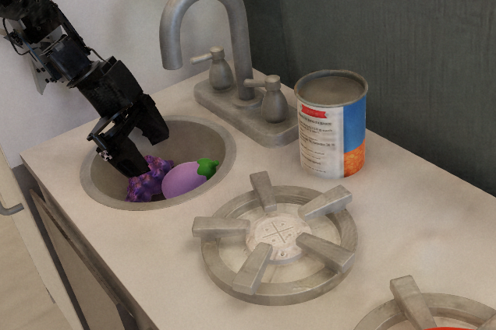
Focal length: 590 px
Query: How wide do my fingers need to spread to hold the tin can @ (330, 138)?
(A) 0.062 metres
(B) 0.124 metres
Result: A
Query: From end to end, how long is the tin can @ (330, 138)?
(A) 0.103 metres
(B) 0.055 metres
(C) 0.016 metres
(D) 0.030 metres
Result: A
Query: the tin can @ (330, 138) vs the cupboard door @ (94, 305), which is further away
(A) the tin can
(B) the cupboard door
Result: B
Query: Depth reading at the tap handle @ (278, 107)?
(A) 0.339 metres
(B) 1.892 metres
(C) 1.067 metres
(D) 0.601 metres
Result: D
